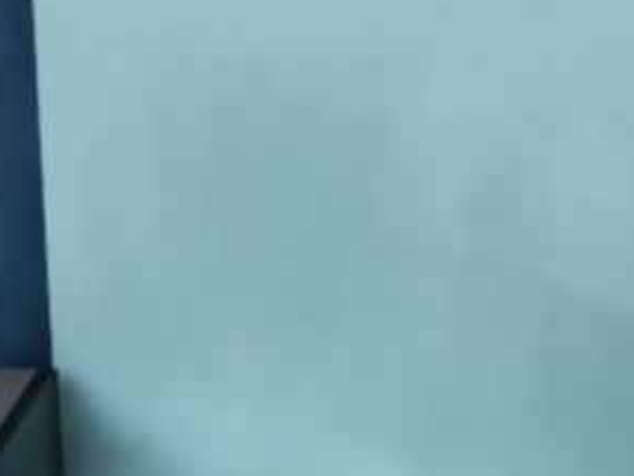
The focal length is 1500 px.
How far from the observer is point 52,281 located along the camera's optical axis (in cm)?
15.0

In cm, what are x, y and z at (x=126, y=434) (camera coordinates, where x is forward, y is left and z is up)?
(15.4, 1.9, -2.0)

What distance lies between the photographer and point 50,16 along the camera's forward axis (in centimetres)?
14.3

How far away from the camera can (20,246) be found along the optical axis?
15.3 cm

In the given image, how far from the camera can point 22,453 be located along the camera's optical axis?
139mm

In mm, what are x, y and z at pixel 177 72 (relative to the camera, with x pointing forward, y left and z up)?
(143, 13, 16)

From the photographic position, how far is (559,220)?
14.3 centimetres

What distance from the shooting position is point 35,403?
14.4 cm

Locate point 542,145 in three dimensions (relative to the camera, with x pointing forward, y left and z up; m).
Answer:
(0.141, -0.021, 0.009)

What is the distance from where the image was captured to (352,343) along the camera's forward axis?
14.8 cm

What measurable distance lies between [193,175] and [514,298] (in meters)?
0.033

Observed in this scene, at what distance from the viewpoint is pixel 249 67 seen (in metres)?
0.142

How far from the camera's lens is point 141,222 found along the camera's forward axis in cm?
14.8

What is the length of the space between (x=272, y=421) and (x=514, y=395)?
0.96 inches

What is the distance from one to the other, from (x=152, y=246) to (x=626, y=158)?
47mm
